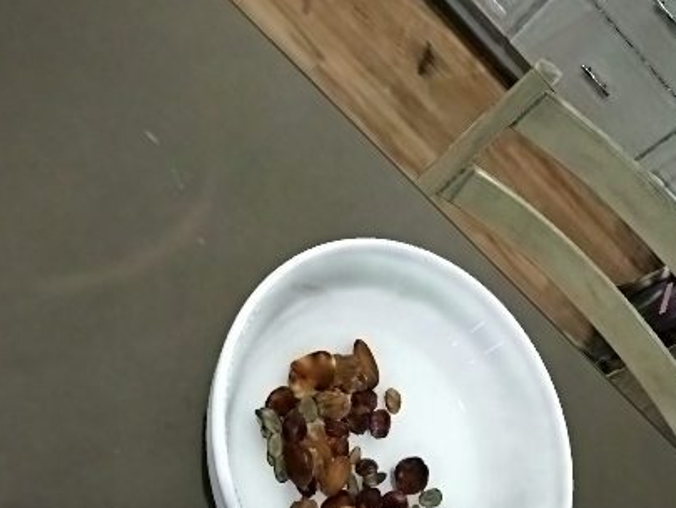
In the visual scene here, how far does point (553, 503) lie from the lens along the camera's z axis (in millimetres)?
272

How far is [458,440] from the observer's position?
31.1 centimetres

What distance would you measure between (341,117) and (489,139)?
181 mm

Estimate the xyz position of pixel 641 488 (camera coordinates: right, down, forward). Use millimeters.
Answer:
(194, 150, 395)

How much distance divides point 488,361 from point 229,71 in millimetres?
219

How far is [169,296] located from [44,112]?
0.101m

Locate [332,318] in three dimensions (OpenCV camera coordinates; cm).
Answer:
(-0.1, 2.9, 30.4)

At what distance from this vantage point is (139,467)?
26.8 cm

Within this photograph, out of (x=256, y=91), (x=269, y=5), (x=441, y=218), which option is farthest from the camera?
(x=269, y=5)

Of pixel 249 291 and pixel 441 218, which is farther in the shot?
pixel 441 218

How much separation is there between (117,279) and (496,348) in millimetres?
173

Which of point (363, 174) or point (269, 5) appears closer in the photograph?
point (363, 174)

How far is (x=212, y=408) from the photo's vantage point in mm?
218

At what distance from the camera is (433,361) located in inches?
12.66

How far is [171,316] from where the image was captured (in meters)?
0.305

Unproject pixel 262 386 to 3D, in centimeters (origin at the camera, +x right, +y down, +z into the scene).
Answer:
(-3.0, 5.5, 27.7)

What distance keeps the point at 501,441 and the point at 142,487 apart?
0.158m

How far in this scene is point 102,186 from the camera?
32.1 centimetres

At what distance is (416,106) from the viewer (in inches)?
79.12

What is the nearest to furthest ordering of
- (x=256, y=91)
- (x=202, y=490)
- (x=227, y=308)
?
(x=202, y=490) < (x=227, y=308) < (x=256, y=91)

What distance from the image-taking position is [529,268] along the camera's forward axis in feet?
6.290

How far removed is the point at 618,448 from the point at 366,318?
0.212m
